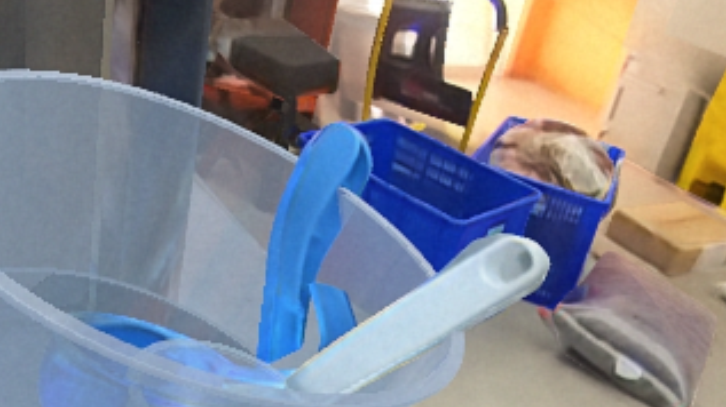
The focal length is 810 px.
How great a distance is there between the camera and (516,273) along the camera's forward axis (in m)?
0.260

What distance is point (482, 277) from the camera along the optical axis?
0.841ft

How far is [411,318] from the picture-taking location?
246 mm

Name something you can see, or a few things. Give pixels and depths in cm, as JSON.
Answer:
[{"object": "white scoop", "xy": [470, 291], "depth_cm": 25.3}, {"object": "blue plastic utensil", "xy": [305, 211], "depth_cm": 30.4}]

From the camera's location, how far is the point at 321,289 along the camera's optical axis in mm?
274

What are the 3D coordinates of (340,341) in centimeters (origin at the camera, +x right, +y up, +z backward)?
(-0.7, -4.2, -24.0)

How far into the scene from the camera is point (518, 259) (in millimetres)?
263

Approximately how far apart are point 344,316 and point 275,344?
0.025 meters

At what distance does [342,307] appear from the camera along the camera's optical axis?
27.3 centimetres

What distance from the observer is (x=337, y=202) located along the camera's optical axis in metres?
0.313

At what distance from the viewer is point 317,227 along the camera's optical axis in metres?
0.307

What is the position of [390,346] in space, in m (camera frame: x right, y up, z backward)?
(0.008, -0.043, -0.241)
